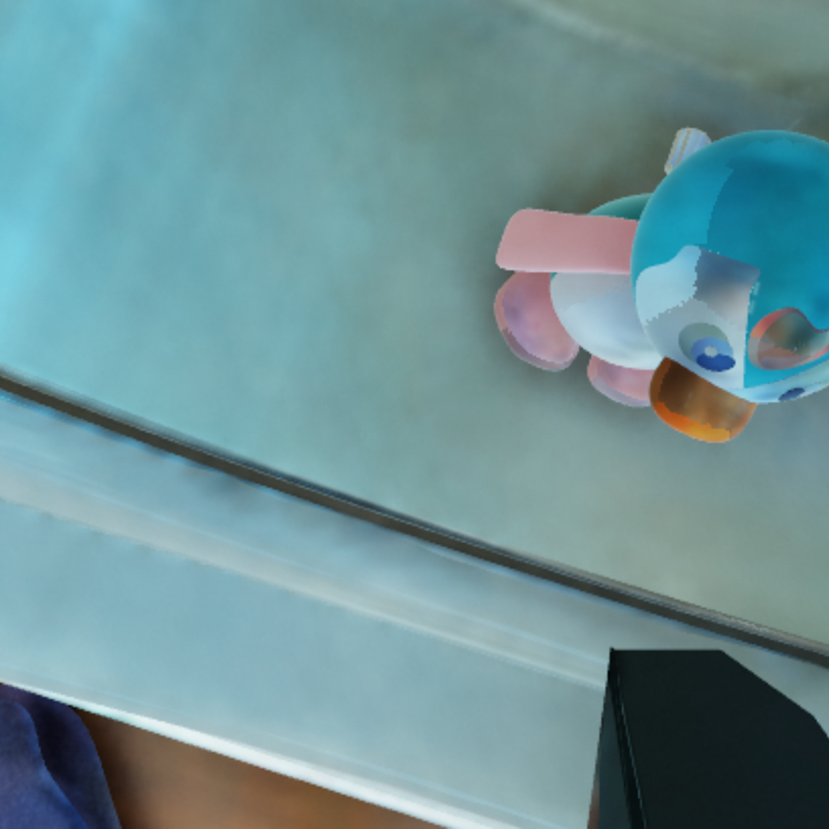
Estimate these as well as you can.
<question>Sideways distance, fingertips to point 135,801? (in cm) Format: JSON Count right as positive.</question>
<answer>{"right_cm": -4.9}</answer>
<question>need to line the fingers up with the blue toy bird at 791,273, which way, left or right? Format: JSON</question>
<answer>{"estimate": "right"}</answer>
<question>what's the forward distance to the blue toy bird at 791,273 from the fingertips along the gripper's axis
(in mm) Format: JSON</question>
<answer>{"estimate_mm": 73}</answer>
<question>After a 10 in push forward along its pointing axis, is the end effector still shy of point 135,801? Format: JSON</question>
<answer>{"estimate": false}</answer>
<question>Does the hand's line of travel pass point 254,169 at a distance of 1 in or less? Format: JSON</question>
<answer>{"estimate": true}</answer>
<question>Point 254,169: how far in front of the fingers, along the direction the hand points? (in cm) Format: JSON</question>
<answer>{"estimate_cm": 12.7}</answer>
